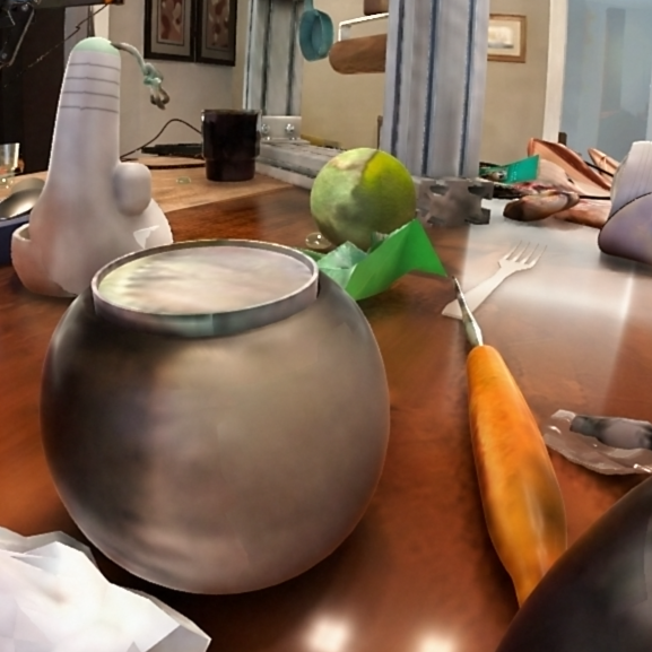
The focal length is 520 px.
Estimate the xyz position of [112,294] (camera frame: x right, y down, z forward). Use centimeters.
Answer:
(-3.6, -0.5, 8.2)

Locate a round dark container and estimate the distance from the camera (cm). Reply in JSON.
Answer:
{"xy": [249, 281], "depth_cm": 8.9}

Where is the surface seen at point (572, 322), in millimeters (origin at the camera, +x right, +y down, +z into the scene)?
(116, -1, 227)

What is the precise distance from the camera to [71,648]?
0.174 feet

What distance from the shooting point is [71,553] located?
6.4cm

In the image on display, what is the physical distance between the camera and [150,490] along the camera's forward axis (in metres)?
0.07

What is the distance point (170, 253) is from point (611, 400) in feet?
0.49

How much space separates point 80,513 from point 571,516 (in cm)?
10.6

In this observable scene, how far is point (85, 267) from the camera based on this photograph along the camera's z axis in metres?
0.23

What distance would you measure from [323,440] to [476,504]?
0.06 metres

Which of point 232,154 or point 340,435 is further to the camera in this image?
point 232,154

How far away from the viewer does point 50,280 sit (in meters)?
0.23

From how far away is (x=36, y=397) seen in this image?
152mm

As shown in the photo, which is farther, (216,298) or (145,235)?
(145,235)

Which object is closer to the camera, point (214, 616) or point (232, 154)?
point (214, 616)

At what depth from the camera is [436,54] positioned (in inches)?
14.69

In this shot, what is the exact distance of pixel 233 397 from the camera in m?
0.07
